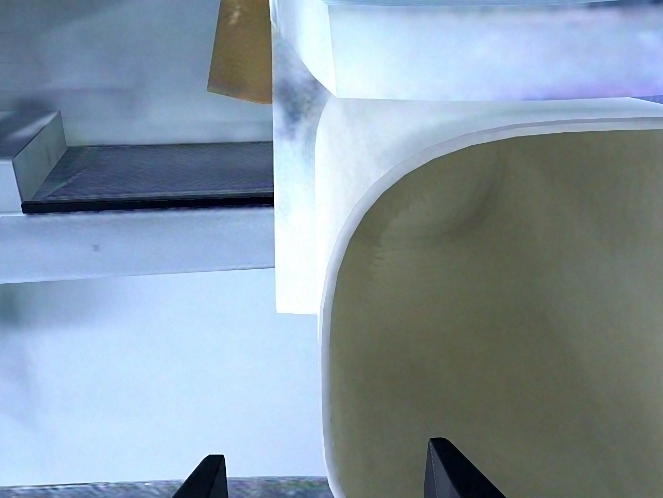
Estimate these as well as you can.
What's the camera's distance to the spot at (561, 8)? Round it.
About 0.11 m
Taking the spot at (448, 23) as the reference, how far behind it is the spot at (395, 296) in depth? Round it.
About 0.14 m
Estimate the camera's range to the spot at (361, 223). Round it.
About 0.29 m
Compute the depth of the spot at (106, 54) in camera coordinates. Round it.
About 0.56 m
